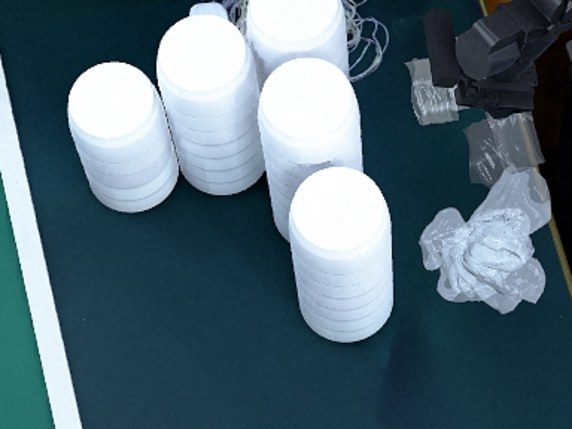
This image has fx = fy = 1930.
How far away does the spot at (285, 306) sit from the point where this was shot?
2.39 m or so.

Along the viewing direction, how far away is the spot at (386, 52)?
Maybe 2.53 m.

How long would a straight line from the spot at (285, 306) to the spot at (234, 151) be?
That's roughly 0.20 m.

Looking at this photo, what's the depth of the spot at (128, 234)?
2.45 m from the camera.

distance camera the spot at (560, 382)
2.33 m from the camera.

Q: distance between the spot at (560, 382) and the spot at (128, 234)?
It's about 0.57 m.

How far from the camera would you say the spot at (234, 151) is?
Depth: 2.36 m.

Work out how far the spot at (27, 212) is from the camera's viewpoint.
Its depth is about 2.45 m.

